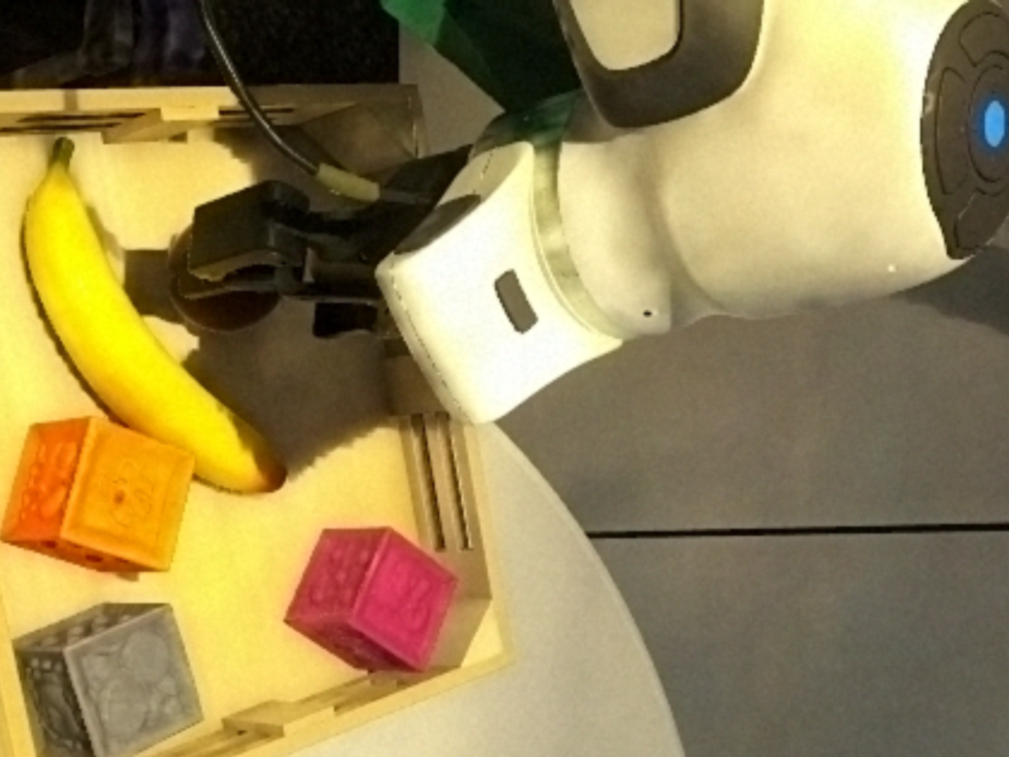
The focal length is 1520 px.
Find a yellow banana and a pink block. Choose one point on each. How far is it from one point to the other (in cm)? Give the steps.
Yellow banana: pixel (92, 335), depth ~ 64.5 cm
Pink block: pixel (380, 582), depth ~ 73.0 cm
Offset in the image plane ~ 15.9 cm
Depth offset = 73.0 - 64.5 = 8.5 cm
Straight-line distance = sqrt(offset in the image plane**2 + depth offset**2) = sqrt(15.9**2 + 8.5**2) = 18.0 cm
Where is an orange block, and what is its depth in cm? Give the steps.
Location: (135, 486)
Edges: (17, 471), (182, 517)
Size in pixels = sqrt((182 - 17)**2 + (517 - 471)**2) = 171 px
Physical size ~ 7.4 cm
Depth = focal length * physical size / size in pixels = 1520 * 7.4 / 171 = 65.8 cm
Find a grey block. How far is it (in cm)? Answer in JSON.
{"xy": [92, 693], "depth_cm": 62.2}
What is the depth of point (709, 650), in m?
1.367
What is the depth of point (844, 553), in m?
1.270
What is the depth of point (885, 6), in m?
0.420
